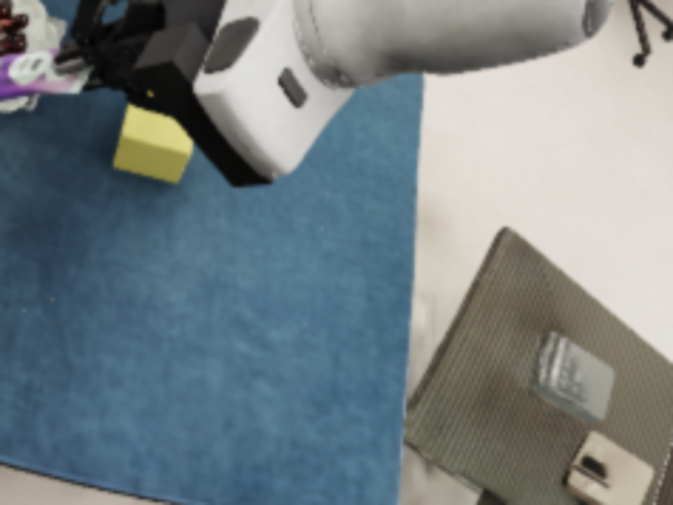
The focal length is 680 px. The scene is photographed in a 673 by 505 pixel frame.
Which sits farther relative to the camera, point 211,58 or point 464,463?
point 464,463

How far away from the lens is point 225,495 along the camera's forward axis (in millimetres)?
604

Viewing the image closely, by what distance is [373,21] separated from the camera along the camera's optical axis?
28.3 centimetres

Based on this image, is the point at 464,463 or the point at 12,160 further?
the point at 464,463

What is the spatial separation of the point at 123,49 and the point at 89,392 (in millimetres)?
343

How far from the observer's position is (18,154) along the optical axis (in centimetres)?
63.5

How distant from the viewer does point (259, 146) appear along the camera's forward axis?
301 mm

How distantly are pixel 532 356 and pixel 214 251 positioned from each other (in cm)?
67.2

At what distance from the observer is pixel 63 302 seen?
60.7 cm

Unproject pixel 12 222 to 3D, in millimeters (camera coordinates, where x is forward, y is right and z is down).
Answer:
(611, -313, -20)

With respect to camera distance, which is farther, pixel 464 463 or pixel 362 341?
pixel 464 463

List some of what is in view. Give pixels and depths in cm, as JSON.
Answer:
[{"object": "cream box", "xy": [594, 475], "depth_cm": 107.2}, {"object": "grey box", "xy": [563, 358], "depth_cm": 112.9}]

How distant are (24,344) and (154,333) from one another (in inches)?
4.92

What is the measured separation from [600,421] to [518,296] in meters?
0.280

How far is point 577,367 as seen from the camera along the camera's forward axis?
113.4 cm

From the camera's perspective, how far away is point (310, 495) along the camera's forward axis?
2.087 feet

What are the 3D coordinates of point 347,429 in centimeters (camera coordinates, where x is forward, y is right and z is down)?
(67.6, 1.0, 18.0)

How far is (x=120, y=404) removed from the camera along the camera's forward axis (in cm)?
59.7
